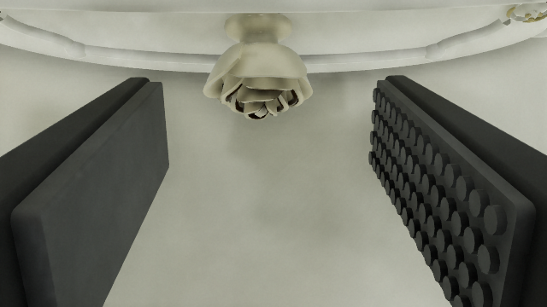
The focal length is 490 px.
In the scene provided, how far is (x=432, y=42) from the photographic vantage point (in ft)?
0.44

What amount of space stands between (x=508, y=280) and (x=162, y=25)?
0.09 m

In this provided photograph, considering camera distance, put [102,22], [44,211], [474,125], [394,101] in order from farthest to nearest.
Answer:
[102,22] → [394,101] → [474,125] → [44,211]

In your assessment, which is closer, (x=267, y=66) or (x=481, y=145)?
(x=481, y=145)

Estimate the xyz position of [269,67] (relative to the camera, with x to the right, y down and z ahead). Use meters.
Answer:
(-0.001, -0.018, 0.103)

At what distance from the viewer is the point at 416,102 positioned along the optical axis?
0.284ft

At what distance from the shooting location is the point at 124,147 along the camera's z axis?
0.08 meters

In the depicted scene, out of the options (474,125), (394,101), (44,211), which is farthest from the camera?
(394,101)

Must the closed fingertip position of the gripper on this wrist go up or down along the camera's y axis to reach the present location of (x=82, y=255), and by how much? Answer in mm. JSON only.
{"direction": "down", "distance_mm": 19}

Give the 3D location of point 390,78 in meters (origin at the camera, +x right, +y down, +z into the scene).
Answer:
(0.025, -0.016, 0.105)

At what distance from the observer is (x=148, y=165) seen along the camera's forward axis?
92 millimetres

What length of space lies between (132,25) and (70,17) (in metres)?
0.01

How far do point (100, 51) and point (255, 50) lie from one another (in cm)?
5.1

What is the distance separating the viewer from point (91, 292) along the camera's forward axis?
2.40 inches

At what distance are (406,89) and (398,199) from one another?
0.02m

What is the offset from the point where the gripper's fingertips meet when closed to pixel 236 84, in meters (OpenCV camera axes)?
(-0.007, -0.008, -0.006)

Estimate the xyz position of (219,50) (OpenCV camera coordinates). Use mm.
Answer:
(-14, -27, 131)

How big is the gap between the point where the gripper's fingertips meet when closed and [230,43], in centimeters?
2.8

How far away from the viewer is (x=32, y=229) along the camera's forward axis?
4.8 cm

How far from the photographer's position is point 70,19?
0.12 metres

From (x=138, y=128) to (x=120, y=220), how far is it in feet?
0.06

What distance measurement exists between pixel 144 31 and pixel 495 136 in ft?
0.28

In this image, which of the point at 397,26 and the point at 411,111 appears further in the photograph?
the point at 397,26

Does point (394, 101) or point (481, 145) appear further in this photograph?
point (394, 101)

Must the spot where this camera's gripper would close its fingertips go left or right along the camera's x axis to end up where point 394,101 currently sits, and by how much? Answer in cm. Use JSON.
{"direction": "right", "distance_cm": 2.4}

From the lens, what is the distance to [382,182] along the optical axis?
0.324 feet

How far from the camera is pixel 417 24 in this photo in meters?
0.12
